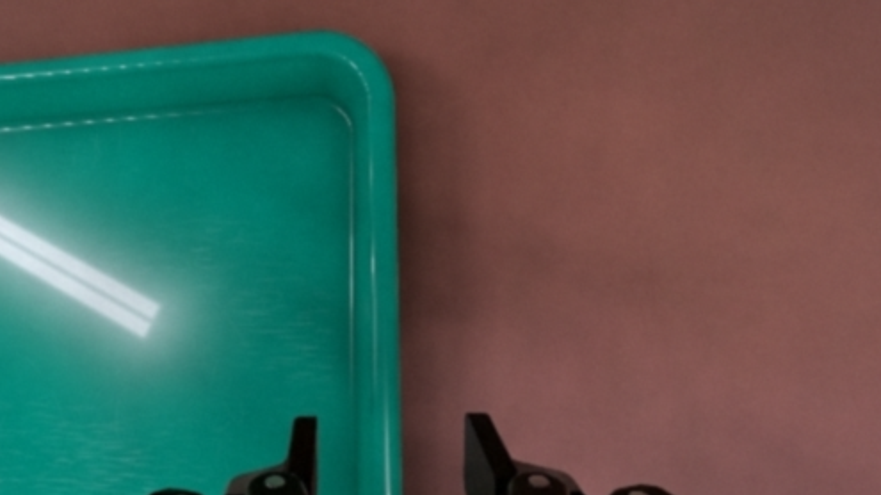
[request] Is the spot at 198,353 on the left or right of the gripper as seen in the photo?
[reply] left
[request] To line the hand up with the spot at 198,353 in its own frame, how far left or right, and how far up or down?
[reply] left: 2.9 in; down: 0.4 in
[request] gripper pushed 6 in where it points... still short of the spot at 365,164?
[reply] no
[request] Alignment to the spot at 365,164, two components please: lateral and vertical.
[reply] left: 0.1 in; up: 2.8 in
